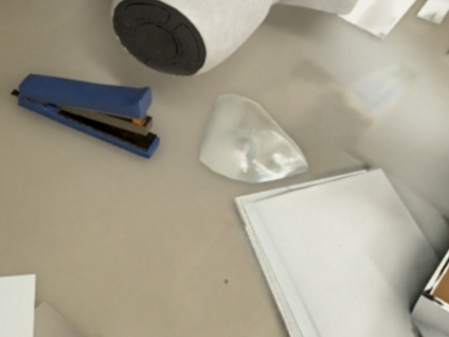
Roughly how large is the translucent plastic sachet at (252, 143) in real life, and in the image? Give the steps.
True span ≈ 8.6 cm
Endpoints: (206, 125), (308, 165)
Span in pixels = √((308 - 206)² + (165 - 125)²) = 110 px
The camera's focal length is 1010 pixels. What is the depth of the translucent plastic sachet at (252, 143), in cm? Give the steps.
Distance = focal length × true span / span in pixels = 1010 × 8.6 / 110 = 79.0 cm
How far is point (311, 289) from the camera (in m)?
0.72
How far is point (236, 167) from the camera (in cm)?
78.0
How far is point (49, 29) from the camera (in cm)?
86.4
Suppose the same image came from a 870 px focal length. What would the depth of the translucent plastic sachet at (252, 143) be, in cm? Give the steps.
Distance = focal length × true span / span in pixels = 870 × 8.6 / 110 = 68.0 cm
